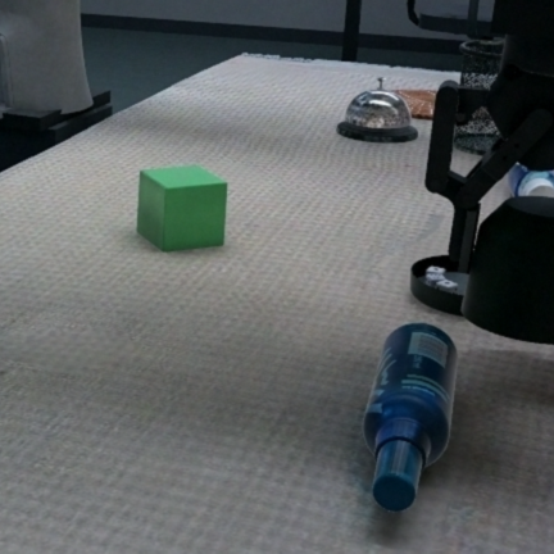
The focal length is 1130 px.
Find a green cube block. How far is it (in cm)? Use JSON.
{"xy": [187, 221], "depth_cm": 83.4}
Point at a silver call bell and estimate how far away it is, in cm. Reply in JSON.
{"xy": [368, 110], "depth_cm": 117.7}
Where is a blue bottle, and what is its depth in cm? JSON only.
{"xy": [418, 371], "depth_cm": 55.8}
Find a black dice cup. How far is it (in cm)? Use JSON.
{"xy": [528, 254], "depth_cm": 60.0}
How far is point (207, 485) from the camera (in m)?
0.530
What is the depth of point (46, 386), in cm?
62.3
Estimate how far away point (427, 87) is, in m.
1.462
